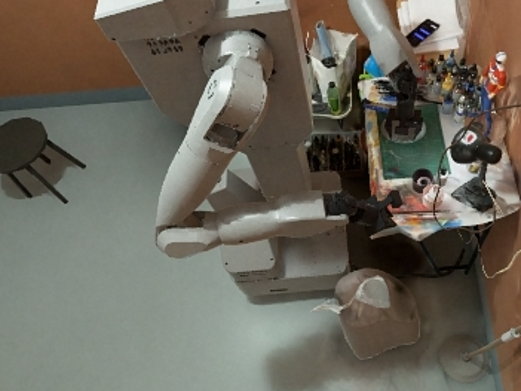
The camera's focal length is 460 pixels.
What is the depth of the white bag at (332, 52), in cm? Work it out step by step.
True size ≈ 30.1 cm
Edge pixels: (320, 90), (340, 32)
Size in the image = √((340 − 320)² + (90 − 32)²) = 61 px
Distance = focal length × true size / size in the image = 460 × 30.1 / 61 = 227.0 cm
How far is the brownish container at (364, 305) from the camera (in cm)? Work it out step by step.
True size ≈ 39.0 cm
Edge pixels: (339, 281), (405, 344)
Size in the image = √((405 − 339)² + (344 − 281)²) = 91 px
Distance = focal length × true size / size in the image = 460 × 39.0 / 91 = 197.1 cm
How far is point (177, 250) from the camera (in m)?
1.179
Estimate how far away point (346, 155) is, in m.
2.340
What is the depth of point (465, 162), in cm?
130.1
